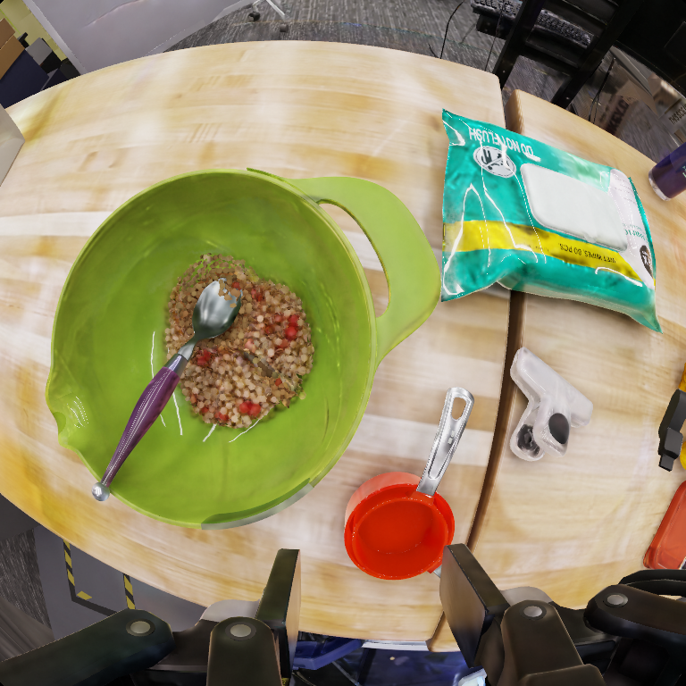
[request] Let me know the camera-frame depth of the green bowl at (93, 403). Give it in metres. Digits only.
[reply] 0.168
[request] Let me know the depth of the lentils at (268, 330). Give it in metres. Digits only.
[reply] 0.220
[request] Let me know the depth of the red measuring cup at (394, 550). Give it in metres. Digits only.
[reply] 0.211
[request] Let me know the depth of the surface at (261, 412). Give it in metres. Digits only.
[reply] 0.213
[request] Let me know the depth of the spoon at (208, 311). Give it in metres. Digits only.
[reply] 0.220
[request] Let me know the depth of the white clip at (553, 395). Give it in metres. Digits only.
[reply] 0.205
